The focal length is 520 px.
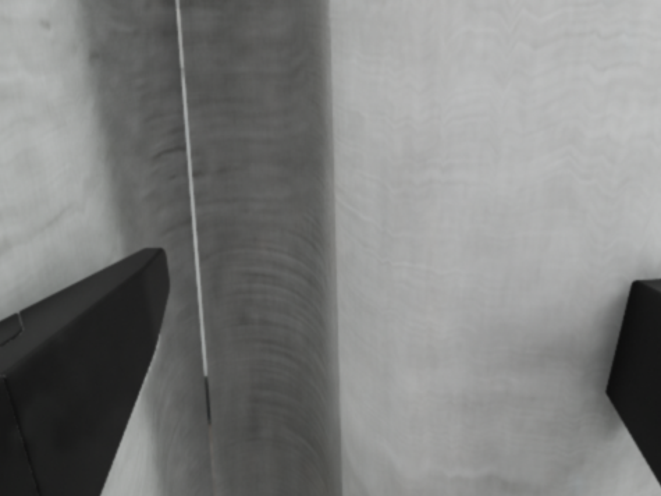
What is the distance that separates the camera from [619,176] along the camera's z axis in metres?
0.080

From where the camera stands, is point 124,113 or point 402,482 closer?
point 402,482

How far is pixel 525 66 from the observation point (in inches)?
2.94

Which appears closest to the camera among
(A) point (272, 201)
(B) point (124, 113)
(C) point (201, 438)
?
(B) point (124, 113)

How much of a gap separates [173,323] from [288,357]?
0.048 m

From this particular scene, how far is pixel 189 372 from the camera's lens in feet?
0.726

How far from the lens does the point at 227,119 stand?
0.520 ft

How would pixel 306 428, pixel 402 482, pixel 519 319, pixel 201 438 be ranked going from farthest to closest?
pixel 201 438 > pixel 306 428 > pixel 402 482 > pixel 519 319

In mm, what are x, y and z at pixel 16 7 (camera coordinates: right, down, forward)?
(-46, -35, 71)

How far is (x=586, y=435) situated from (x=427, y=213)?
0.177 feet

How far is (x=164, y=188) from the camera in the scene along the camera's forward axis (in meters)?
0.182

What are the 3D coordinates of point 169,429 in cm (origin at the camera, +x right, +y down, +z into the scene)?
(-6.3, 7.0, 20.6)

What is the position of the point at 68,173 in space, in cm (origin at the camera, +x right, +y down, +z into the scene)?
(-4.6, -1.3, 8.9)

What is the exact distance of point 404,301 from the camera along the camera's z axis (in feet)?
0.325

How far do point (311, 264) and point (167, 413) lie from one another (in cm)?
9.0

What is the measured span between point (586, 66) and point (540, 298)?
0.039 m

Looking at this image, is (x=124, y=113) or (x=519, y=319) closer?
(x=519, y=319)

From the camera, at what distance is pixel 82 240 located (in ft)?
0.311

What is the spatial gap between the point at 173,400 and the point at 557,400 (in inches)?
6.10

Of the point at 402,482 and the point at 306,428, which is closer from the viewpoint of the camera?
the point at 402,482

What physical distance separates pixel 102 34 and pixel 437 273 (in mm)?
105

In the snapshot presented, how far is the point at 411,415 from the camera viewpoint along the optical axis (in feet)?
0.361

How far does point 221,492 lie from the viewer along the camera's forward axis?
0.708 feet
